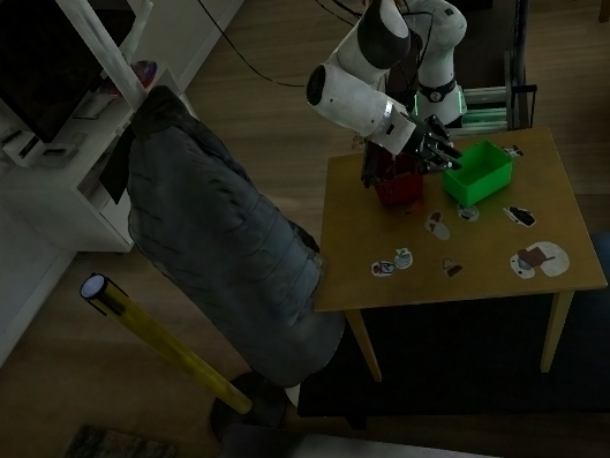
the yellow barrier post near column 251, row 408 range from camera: 1.8m
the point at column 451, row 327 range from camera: 1.4m
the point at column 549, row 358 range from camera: 1.2m
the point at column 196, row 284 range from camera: 1.0m
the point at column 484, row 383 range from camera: 1.3m
